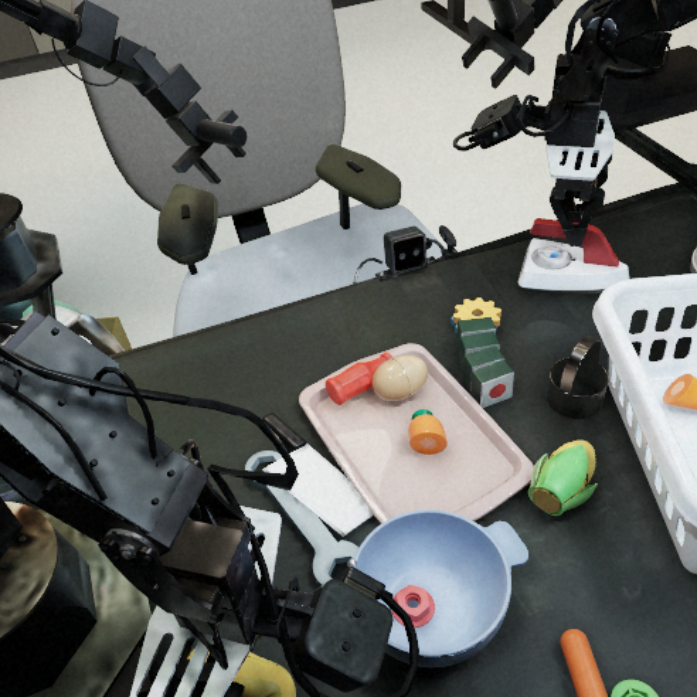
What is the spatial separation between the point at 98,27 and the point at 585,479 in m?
0.69

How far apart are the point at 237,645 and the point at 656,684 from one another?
0.31 metres

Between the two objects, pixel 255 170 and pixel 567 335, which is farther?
pixel 255 170

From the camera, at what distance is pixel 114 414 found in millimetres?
328

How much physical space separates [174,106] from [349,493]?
0.51 metres

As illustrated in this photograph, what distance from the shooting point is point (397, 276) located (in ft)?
2.83

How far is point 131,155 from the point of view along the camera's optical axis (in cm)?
128.9

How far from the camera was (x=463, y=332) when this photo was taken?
2.373ft

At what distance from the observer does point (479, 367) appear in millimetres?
690

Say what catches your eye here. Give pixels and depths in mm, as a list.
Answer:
- sushi slice (488,387): 675 mm

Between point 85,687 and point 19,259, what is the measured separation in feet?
1.80

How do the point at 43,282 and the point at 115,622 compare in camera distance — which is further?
the point at 43,282

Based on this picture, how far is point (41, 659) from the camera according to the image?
477 millimetres

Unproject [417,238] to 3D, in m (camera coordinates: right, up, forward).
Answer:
(0.083, 0.131, 0.841)

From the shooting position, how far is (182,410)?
73.1 centimetres

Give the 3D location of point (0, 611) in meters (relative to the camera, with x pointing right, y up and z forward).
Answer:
(-0.229, -0.173, 0.460)

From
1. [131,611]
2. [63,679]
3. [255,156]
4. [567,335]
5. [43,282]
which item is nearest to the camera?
[63,679]

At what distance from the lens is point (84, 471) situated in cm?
30.2
